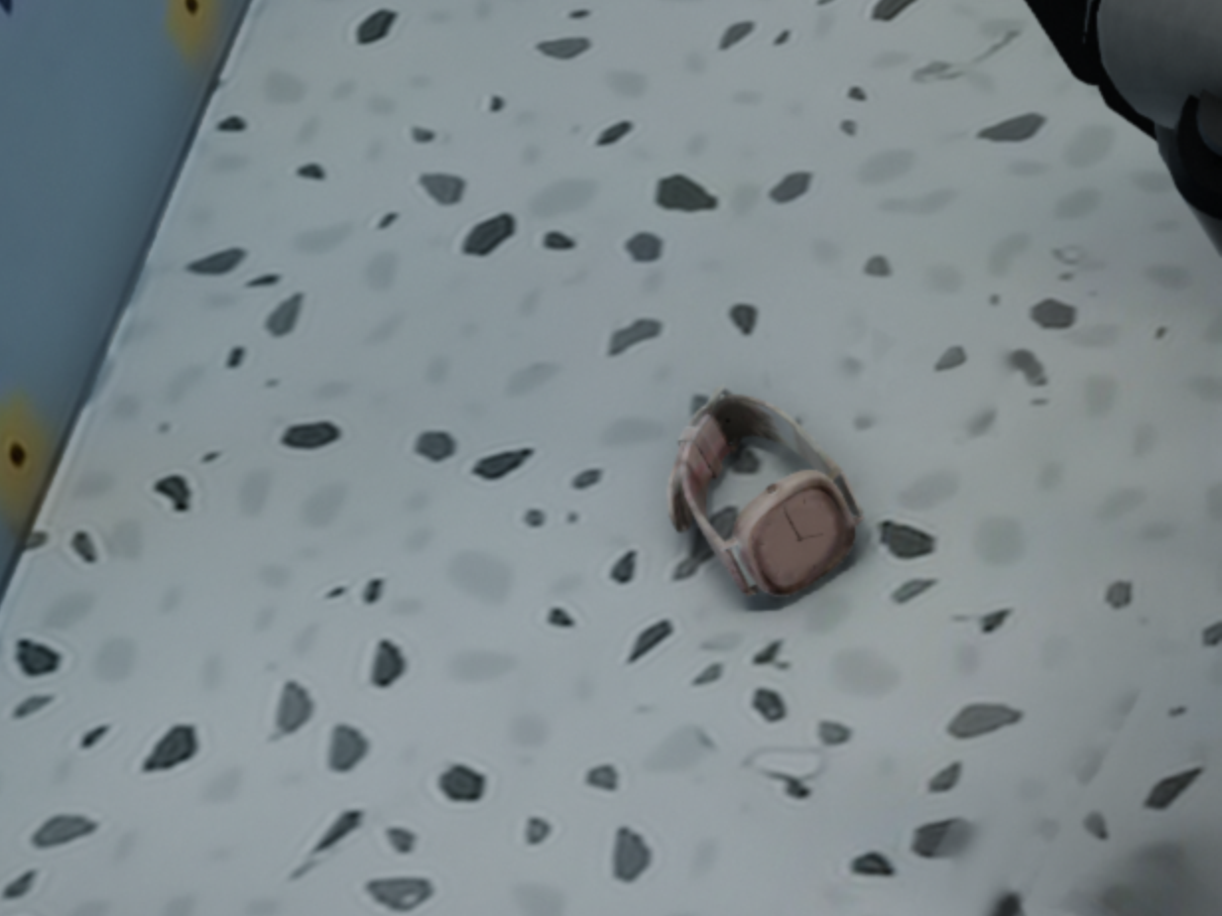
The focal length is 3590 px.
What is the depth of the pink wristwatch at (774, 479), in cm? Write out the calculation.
True span ≈ 4.4 cm
Edge pixels: (711, 547), (813, 438)
Apparent span = √((813 − 711)² + (547 − 438)²) = 149 px
Distance from the camera = focal length × true span / apparent span = 3590 × 4.4 / 149 = 106.0 cm
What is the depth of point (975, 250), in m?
1.10
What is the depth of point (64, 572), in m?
1.12
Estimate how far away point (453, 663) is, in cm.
104.5
